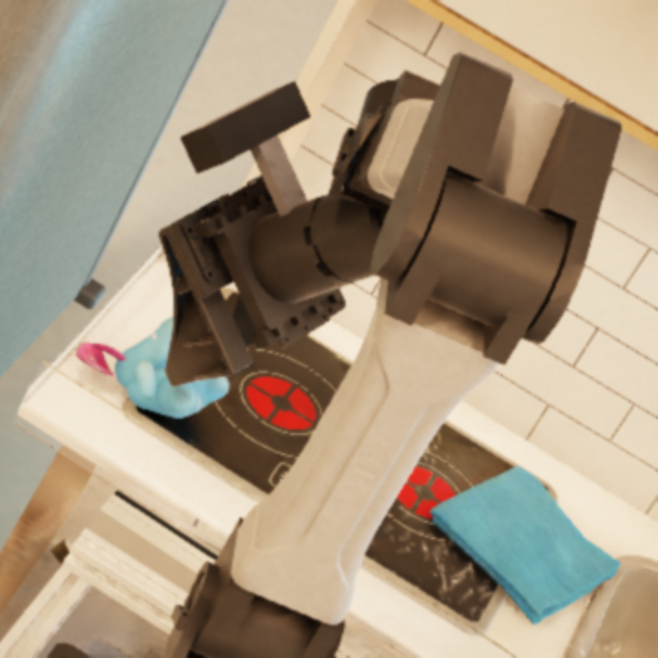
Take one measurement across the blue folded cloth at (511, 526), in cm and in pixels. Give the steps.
True size ≈ 10.7 cm
Opposite edges: (472, 486), (580, 597)
Size in the image = √((580 - 472)² + (597 - 486)²) = 155 px
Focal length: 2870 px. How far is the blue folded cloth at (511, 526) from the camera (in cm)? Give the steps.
Distance from the camera = focal length · true size / size in the image = 2870 · 10.7 / 155 = 198.1 cm
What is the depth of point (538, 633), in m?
1.90
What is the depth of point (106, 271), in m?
2.96
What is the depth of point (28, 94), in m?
2.12
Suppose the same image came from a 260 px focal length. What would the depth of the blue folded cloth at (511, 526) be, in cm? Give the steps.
Distance from the camera = focal length · true size / size in the image = 260 · 10.7 / 155 = 17.9 cm
